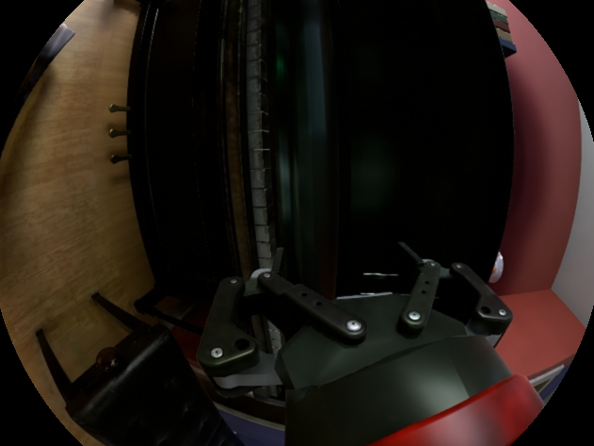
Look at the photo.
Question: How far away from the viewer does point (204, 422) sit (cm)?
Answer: About 43.1 cm

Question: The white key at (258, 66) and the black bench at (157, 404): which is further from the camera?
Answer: The black bench

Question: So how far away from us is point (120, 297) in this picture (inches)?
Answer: About 24.9 in

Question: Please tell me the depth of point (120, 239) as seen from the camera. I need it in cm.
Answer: About 65.5 cm

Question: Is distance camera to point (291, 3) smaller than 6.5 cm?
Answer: Nope

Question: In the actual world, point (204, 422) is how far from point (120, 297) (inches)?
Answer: About 23.2 in

